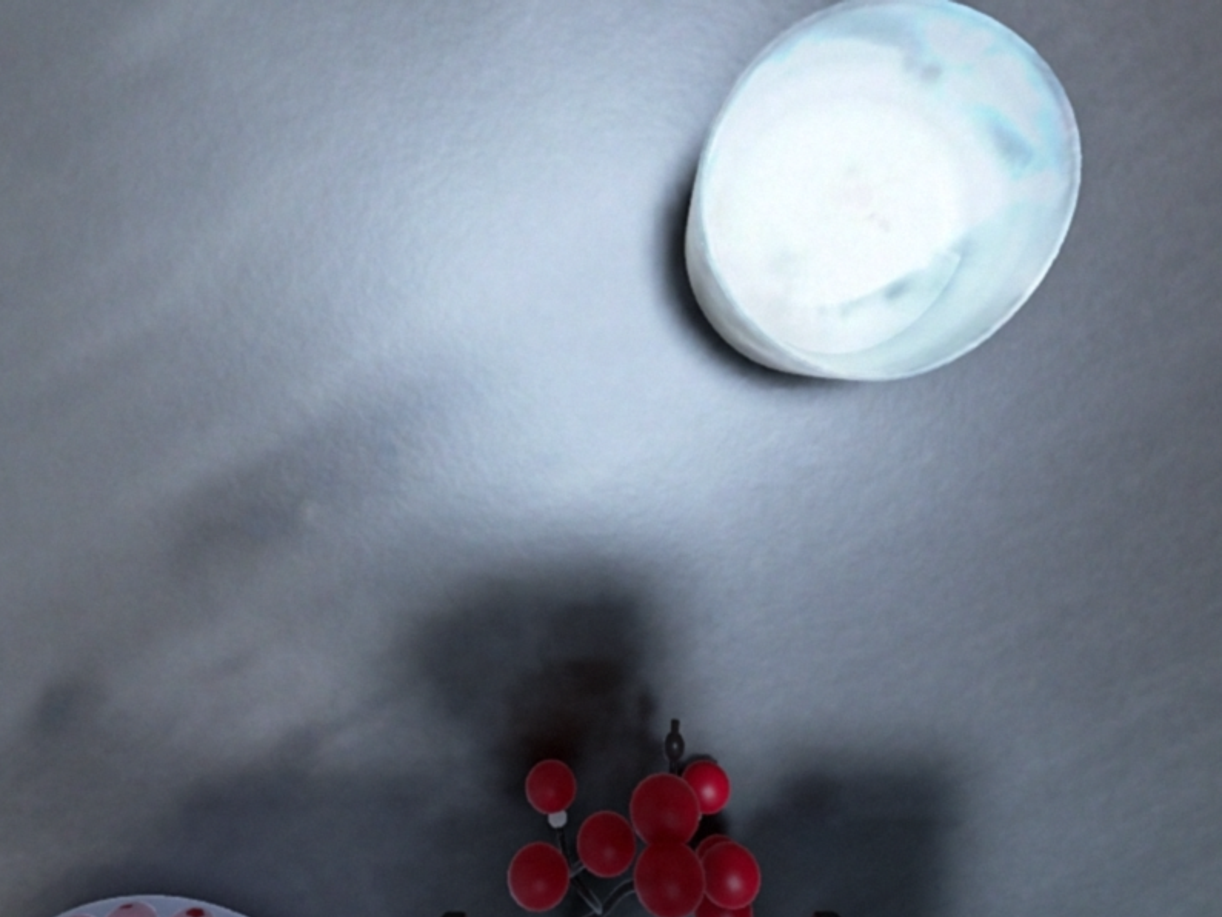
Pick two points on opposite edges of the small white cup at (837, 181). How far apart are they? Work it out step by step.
True span ≈ 6.2 cm
Endpoints: (700, 158), (1070, 220)
Span in pixels = √((1070 - 700)² + (220 - 158)²) = 375 px
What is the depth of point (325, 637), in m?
0.16
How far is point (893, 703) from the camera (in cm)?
17.2
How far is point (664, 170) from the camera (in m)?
0.15
